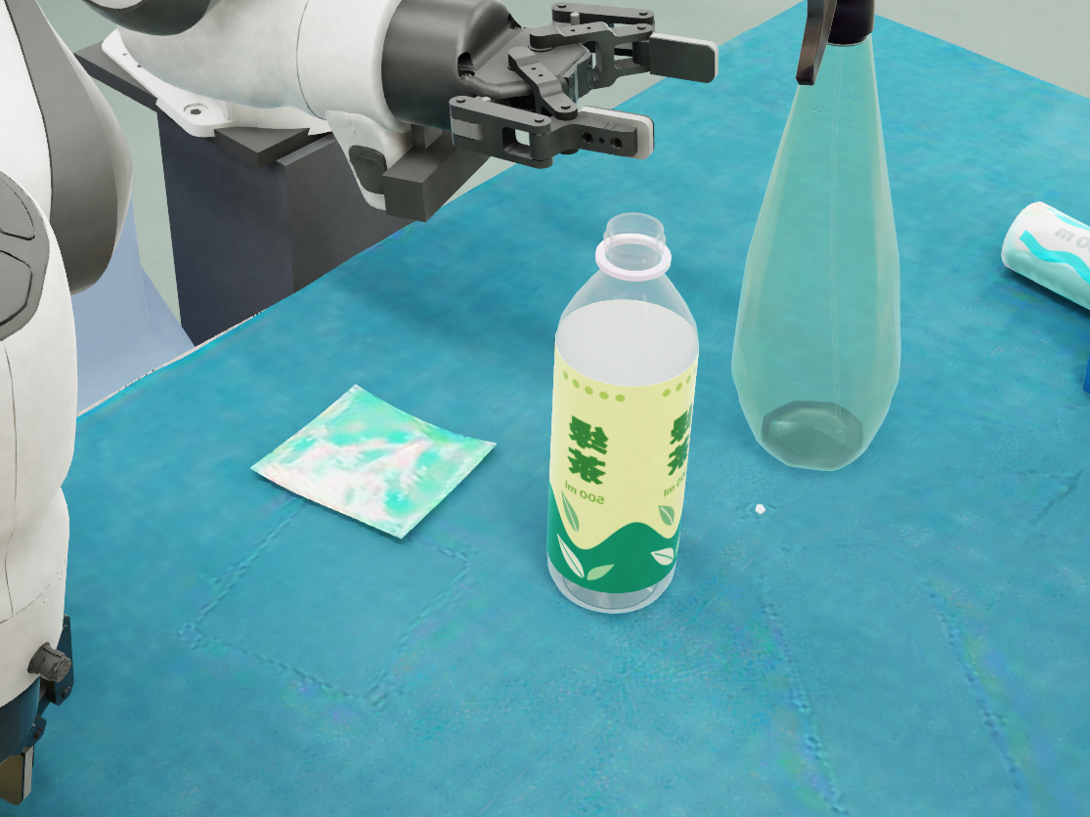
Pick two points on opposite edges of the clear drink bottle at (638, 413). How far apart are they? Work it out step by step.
Real size ≈ 6.6 cm
Opposite edges: (552, 408), (691, 417)
Size in pixels = √((691 − 552)² + (417 − 408)²) = 139 px
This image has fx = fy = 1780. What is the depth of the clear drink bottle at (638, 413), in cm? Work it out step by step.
Distance from the camera = focal length × real size / size in pixels = 1780 × 6.6 / 139 = 84.5 cm
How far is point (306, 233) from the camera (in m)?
1.27
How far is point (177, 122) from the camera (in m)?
1.25
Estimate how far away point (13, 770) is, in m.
0.72
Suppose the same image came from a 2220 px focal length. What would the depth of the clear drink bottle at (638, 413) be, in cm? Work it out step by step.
Distance from the camera = focal length × real size / size in pixels = 2220 × 6.6 / 139 = 105.4 cm
